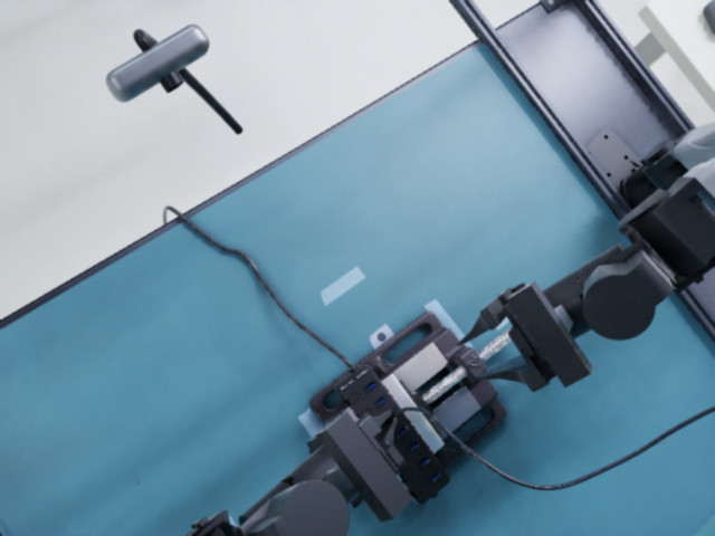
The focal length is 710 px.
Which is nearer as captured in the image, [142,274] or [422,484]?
[422,484]

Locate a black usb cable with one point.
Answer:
(554, 487)

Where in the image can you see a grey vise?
[409,364]

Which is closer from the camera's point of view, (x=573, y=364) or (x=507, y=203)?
(x=573, y=364)

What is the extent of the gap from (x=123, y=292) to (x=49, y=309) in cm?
8.3

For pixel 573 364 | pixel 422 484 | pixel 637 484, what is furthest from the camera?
pixel 637 484

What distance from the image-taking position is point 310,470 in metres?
0.64

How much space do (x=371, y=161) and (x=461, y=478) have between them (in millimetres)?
418

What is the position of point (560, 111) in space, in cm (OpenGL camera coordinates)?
(29.0, 22.4, -100.8)

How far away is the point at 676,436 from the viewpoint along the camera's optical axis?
0.92m

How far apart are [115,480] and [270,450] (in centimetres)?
17.4

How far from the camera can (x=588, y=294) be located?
0.59m

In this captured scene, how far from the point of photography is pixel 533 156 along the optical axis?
980 millimetres

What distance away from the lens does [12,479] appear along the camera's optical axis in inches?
30.12

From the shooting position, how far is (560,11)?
1.05 m

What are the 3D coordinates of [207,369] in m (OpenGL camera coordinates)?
(-0.177, -0.119, -0.831)

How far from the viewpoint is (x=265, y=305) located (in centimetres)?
86.1

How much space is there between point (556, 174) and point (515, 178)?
0.204 ft

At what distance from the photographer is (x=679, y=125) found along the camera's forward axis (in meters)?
1.02
